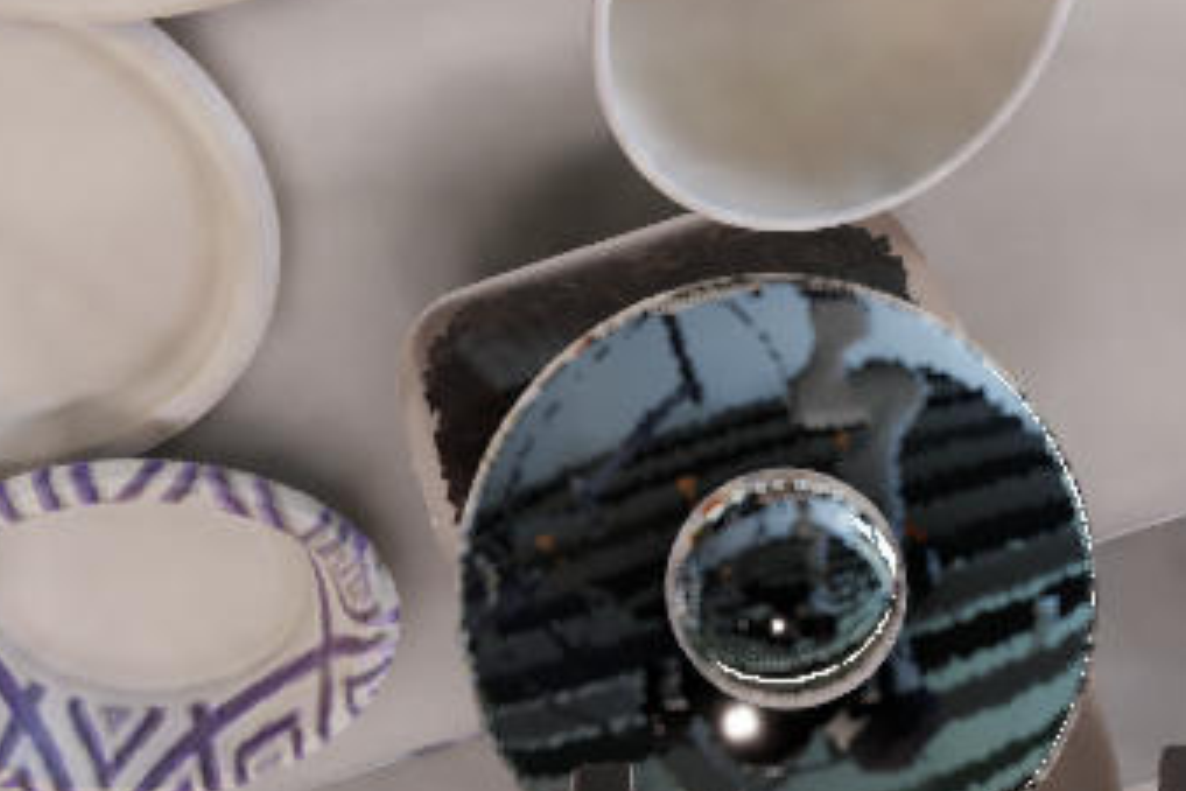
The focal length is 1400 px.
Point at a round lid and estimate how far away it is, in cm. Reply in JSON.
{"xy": [767, 691], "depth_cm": 24.8}
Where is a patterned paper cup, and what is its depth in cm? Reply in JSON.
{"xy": [802, 33], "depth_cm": 30.7}
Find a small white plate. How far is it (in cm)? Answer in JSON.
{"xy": [40, 299], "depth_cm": 36.4}
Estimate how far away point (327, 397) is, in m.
0.41
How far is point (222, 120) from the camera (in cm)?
33.0
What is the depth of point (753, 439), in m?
0.27
